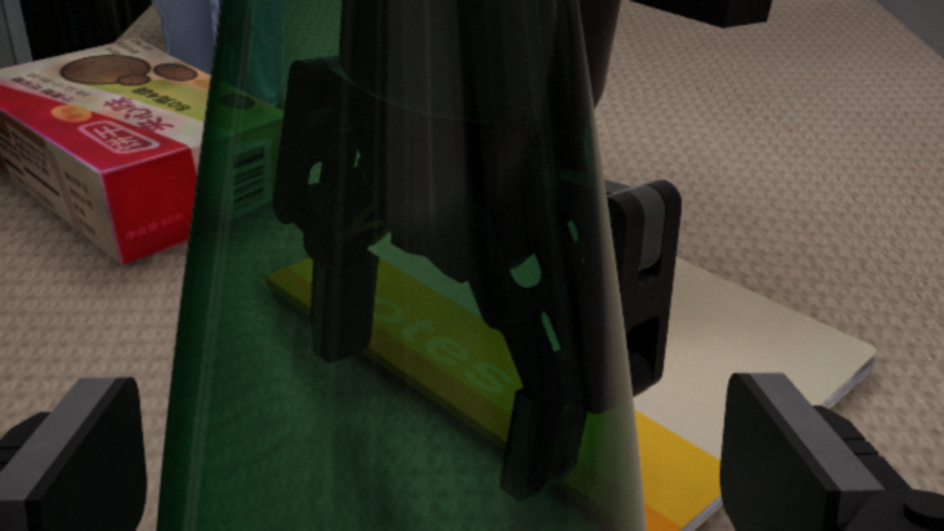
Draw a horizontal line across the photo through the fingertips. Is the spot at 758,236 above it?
yep
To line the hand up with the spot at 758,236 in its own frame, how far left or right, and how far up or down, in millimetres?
right: 162 millimetres, down: 63 millimetres
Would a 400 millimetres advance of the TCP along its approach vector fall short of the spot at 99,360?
nope
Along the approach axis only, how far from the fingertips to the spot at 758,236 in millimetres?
roughly 335 millimetres
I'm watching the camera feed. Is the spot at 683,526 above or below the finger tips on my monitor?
below
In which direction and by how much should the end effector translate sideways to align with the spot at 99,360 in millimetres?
left: 132 millimetres
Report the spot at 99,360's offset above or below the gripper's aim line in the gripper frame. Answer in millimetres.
down: 85 millimetres
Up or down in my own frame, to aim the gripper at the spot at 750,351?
down
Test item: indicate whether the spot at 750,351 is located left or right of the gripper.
right
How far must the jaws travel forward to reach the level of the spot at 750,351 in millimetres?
roughly 229 millimetres
